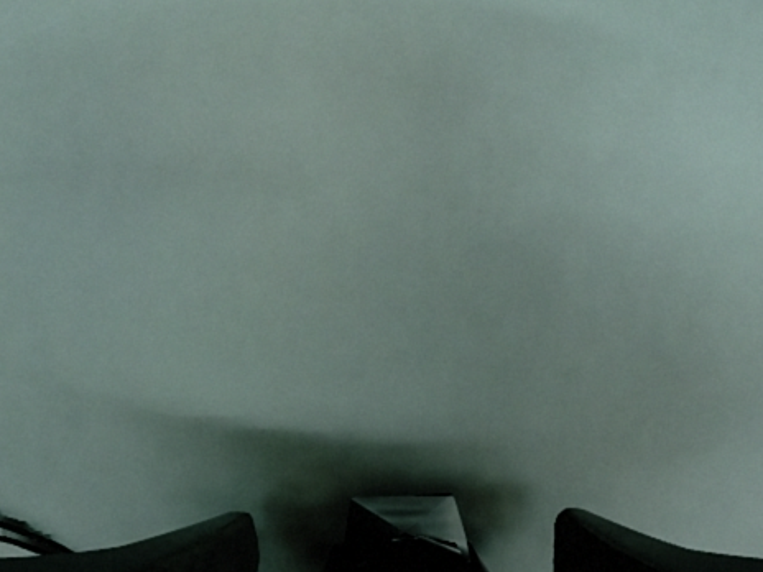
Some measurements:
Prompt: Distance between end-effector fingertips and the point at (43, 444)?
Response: 10.2 centimeters

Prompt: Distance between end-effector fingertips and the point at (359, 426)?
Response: 2.8 centimeters

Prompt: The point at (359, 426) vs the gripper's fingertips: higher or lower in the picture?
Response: higher

